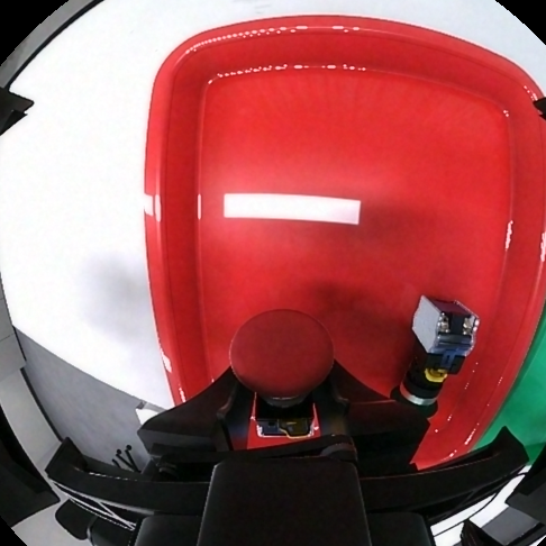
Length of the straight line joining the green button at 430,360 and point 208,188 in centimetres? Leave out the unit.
16.9
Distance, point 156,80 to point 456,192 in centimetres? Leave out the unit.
19.7
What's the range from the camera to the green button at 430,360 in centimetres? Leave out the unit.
11.1
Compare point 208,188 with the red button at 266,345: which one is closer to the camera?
red button at 266,345
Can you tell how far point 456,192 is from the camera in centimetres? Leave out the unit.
11.7
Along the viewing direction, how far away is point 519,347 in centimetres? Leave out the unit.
9.8
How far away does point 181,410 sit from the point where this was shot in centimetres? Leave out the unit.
6.0
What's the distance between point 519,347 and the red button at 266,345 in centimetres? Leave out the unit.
16.4
